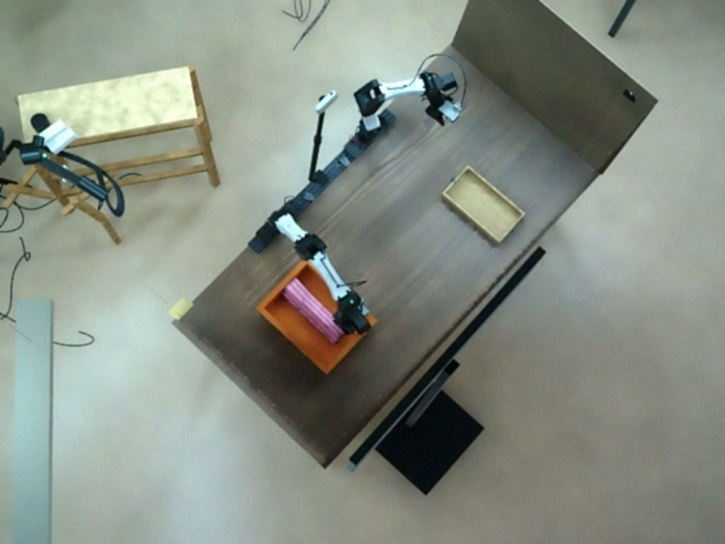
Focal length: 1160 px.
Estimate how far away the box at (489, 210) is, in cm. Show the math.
Real size ≈ 31.3 cm
Opposite edges: (452, 178), (511, 229)
Apparent size = √((511 - 452)² + (229 - 178)²) = 78 px
Distance = focal length · real size / apparent size = 1160 · 31.3 / 78 = 465.5 cm
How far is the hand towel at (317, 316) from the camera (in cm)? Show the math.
Real size ≈ 29.2 cm
Opposite edges: (287, 285), (340, 339)
Apparent size = √((340 - 287)² + (339 - 285)²) = 76 px
Distance = focal length · real size / apparent size = 1160 · 29.2 / 76 = 445.7 cm
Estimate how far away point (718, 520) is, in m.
5.151
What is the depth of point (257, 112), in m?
5.510
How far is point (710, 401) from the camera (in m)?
5.274
